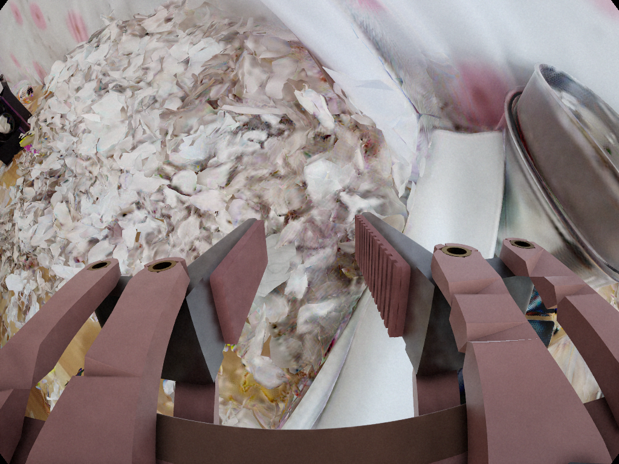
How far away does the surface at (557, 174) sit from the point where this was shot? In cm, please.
8.2 cm
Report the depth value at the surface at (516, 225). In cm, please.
12.3 cm
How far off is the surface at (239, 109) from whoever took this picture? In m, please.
0.140 m
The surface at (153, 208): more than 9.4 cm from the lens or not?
yes
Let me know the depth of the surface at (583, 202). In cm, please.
7.2 cm
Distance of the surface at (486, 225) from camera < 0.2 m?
yes
